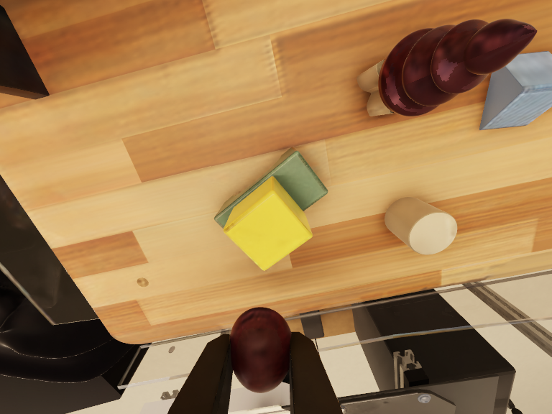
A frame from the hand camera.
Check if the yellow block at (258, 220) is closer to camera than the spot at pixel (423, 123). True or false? true
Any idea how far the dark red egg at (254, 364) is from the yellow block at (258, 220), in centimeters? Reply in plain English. Straight-line distance, the dark red egg at (254, 364) to the yellow block at (258, 220): 6.3 centimeters.
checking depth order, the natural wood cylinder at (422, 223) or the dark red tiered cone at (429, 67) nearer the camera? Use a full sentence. In this photo, of the natural wood cylinder at (422, 223) and the dark red tiered cone at (429, 67), the one closer to the camera is the dark red tiered cone.
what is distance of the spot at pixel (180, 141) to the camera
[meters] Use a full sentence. The estimated depth of the spot at pixel (180, 141) from the camera is 0.134 meters.
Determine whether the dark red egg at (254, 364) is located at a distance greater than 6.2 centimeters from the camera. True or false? true
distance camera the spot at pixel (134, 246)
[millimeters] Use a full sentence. The distance from the camera to the spot at pixel (134, 246) is 159 millimeters.
